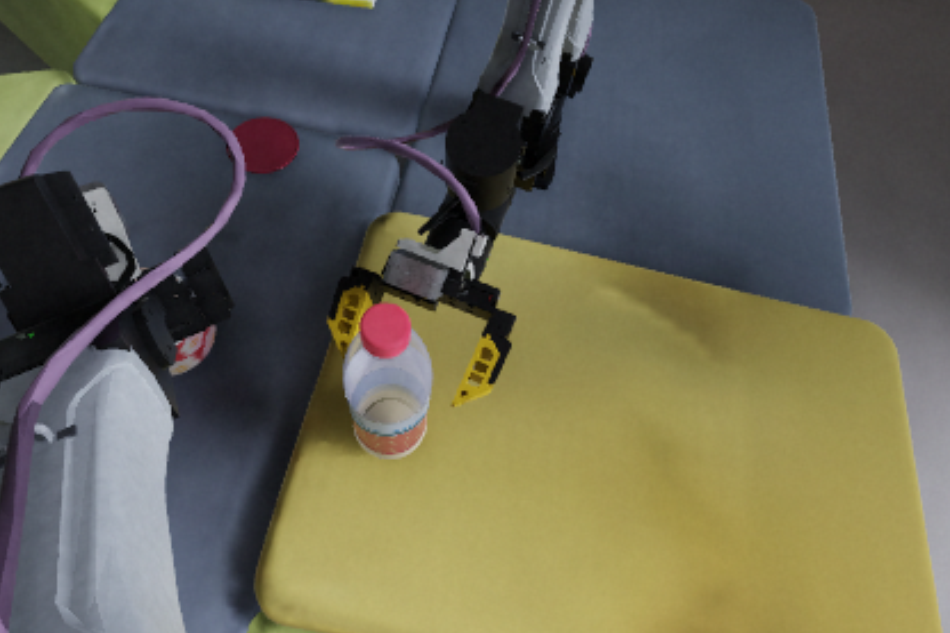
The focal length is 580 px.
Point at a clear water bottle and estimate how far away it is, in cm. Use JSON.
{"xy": [403, 414], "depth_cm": 41.6}
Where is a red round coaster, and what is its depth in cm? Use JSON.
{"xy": [272, 145], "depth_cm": 73.8}
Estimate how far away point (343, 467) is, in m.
0.536
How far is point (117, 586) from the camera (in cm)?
16.4
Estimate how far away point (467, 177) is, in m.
0.427
